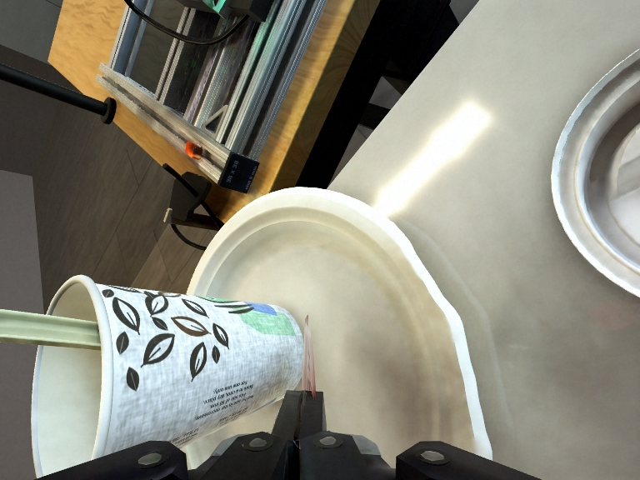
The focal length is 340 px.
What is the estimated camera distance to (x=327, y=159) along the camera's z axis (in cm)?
40.4

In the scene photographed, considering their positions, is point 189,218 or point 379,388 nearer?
point 379,388

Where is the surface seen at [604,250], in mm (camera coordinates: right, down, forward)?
(96, 4, 116)

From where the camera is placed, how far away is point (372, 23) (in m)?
0.353

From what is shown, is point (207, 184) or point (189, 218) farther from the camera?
point (189, 218)

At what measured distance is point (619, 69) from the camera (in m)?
0.116

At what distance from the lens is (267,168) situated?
0.366m

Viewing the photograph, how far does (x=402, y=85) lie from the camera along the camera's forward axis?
467mm

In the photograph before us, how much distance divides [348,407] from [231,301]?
8.6 cm

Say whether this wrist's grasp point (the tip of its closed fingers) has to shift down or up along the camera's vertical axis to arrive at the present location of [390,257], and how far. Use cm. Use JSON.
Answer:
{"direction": "up", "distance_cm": 5.0}

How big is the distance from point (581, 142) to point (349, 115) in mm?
296

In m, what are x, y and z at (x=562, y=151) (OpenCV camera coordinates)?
(0.089, -0.033, 0.127)

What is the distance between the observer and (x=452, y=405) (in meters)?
0.134

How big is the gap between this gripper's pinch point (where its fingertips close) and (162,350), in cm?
6.4

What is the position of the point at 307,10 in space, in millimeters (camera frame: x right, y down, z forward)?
(-13, -226, 340)

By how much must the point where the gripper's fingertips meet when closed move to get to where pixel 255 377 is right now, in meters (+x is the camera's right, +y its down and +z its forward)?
(-0.027, 0.010, 0.063)

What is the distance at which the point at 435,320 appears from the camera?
0.141 m

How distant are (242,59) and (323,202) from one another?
30.1 cm

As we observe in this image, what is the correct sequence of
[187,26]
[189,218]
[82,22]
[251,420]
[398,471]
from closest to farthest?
[398,471] < [251,420] < [189,218] < [187,26] < [82,22]

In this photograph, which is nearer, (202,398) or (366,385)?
(202,398)

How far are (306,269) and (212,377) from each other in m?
0.087

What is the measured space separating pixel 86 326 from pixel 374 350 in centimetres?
12.8

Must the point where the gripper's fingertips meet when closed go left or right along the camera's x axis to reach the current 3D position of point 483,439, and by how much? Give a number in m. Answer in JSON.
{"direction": "right", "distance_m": 0.065}

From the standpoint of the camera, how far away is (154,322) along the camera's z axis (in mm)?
140

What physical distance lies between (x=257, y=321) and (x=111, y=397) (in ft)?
0.269

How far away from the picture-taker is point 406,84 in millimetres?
456

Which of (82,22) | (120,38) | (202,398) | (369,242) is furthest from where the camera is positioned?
(82,22)
